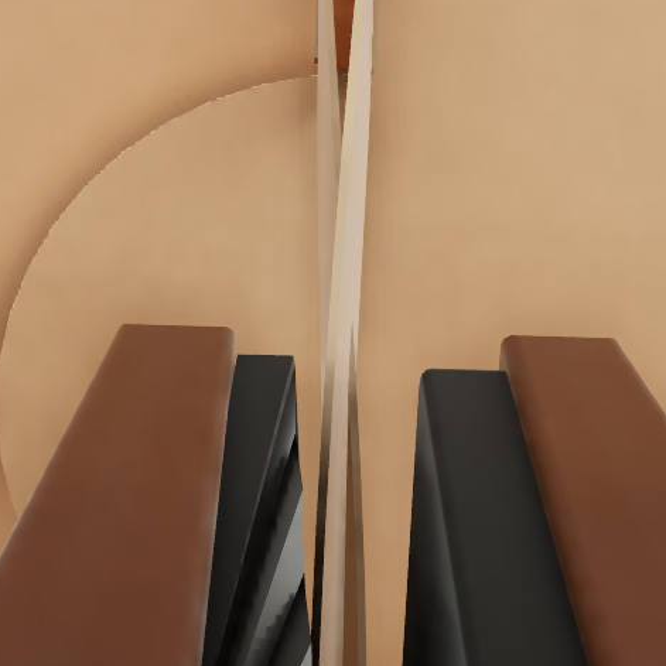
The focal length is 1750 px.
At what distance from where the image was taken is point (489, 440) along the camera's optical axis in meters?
0.056

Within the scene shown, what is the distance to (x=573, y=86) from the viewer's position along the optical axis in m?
0.101

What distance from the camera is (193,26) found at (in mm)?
106

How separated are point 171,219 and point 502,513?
0.165 feet

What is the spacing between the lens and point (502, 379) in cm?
6.1

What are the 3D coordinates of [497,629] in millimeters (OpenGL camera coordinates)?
(4, -8, -45)

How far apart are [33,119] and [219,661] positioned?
69 millimetres

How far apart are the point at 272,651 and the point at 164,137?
56mm

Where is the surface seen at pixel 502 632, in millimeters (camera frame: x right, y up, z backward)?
(4, -8, -45)

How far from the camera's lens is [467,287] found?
0.102m

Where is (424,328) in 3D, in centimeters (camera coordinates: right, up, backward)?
(0.5, 0.0, -10.1)

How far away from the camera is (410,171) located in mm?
99

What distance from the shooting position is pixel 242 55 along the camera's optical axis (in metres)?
0.106

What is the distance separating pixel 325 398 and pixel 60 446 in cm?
1.5

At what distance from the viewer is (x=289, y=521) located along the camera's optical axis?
50mm

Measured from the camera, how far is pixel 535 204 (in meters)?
0.102
